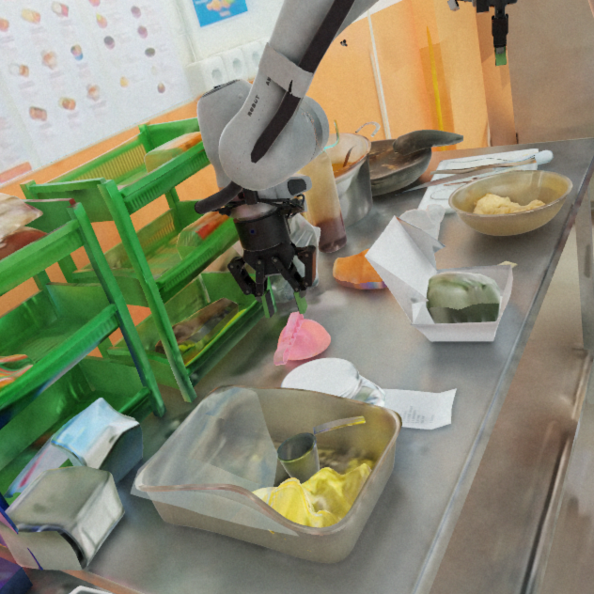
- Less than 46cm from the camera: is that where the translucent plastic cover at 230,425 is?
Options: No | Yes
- No
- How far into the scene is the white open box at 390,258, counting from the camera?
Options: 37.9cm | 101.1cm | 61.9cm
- 101.1cm
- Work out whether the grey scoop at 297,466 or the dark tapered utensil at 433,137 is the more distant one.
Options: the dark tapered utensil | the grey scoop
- the dark tapered utensil
